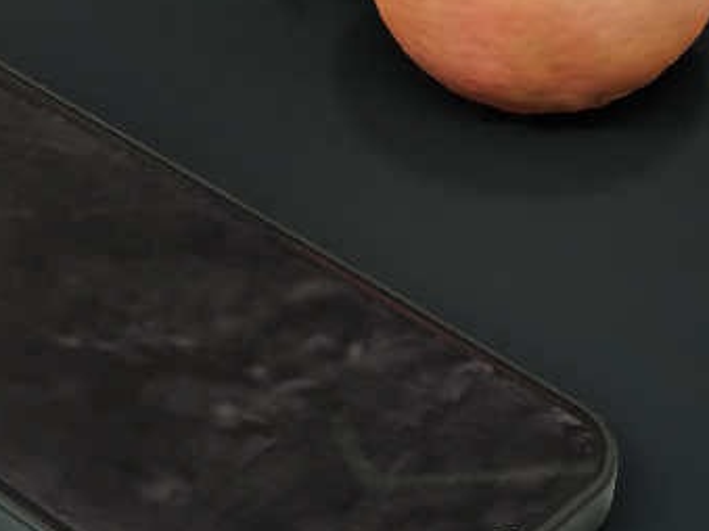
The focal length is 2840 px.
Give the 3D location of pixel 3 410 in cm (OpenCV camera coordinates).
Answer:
(-5.6, 2.3, 45.2)

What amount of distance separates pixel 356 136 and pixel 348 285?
0.058m

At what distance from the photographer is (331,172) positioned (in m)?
0.522

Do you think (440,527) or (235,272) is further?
(235,272)

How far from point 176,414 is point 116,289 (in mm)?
33

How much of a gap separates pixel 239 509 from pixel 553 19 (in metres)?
0.118

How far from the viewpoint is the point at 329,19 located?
1.835 feet

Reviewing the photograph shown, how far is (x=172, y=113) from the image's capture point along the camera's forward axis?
1.750 ft

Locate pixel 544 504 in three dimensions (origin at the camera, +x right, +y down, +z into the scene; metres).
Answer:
(0.030, 0.037, 0.442)

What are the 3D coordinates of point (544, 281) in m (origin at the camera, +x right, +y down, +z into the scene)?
(0.034, 0.003, 0.502)

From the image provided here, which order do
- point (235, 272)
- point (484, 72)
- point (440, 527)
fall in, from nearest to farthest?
point (440, 527), point (235, 272), point (484, 72)

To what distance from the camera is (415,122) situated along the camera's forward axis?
0.535m

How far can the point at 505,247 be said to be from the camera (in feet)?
1.669

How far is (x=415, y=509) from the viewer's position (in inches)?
17.30

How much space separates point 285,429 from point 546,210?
0.289ft

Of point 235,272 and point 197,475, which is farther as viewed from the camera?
point 235,272

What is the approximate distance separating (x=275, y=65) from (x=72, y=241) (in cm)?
7.8

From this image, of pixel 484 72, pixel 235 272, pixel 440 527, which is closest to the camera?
pixel 440 527

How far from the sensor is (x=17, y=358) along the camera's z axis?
46.2 cm

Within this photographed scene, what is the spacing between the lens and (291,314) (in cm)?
47.3

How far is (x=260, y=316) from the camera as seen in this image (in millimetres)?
472

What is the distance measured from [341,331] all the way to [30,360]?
52mm
